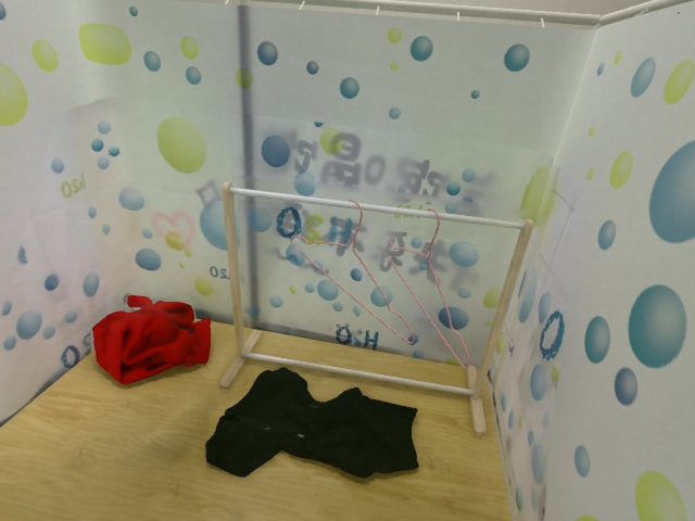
Input: hey which is further back, the surface at (368, 7) or the surface at (136, 296)
Reply in plain English.
Output: In terms of distance to the camera, between the surface at (368, 7) and the surface at (136, 296) the larger belongs to the surface at (136, 296).
Input: hey which is further back, the red shirt at pixel (155, 345) or the black shirt at pixel (252, 439)
Reply in plain English.
Output: In terms of distance to the camera, between the red shirt at pixel (155, 345) and the black shirt at pixel (252, 439) the larger belongs to the red shirt.
Input: hey which is further back, the surface at (277, 452) or the surface at (152, 338)
Reply in plain English.
Output: In terms of distance to the camera, between the surface at (277, 452) and the surface at (152, 338) the larger belongs to the surface at (152, 338).
Input: hey which is further back, the surface at (306, 455) or the surface at (144, 376)
Reply in plain English.
Output: In terms of distance to the camera, between the surface at (306, 455) and the surface at (144, 376) the larger belongs to the surface at (144, 376).
Input: dist the surface at (306, 455) to the red shirt at pixel (155, 345)? Reply in plain English.
Output: From the surface at (306, 455) to the red shirt at pixel (155, 345) it is 439 millimetres.
Input: Please tell me the depth of the surface at (622, 14) as seen from the camera. Reply in plain English.
Output: In camera coordinates, the surface at (622, 14) has a depth of 654 millimetres.
Input: What's the 3D distance the surface at (136, 296) to the black shirt at pixel (252, 439)? Reply in plain English.
Output: The straight-line distance between the surface at (136, 296) and the black shirt at pixel (252, 439) is 519 millimetres.
Input: How far is the surface at (622, 14) away from the surface at (277, 452)? Reply in plain English.
Output: distance from the surface at (622, 14) to the surface at (277, 452) is roughly 997 millimetres
